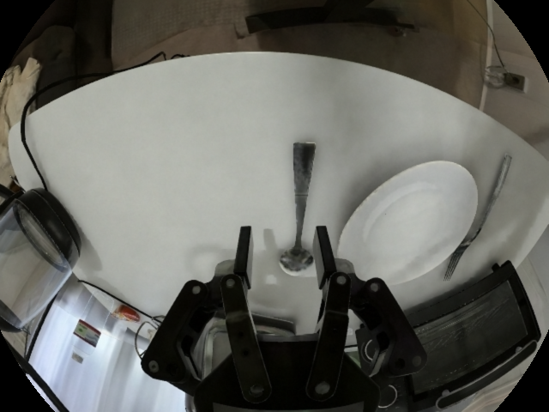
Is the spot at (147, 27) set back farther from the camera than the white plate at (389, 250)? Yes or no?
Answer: yes
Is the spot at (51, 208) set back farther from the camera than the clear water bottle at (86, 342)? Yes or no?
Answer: no
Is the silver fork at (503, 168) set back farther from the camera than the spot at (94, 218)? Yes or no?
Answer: no
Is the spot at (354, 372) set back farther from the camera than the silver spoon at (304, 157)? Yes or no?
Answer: no
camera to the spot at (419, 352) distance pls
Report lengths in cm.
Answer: 6.4 centimeters
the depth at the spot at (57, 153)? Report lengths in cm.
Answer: 14.7 centimeters
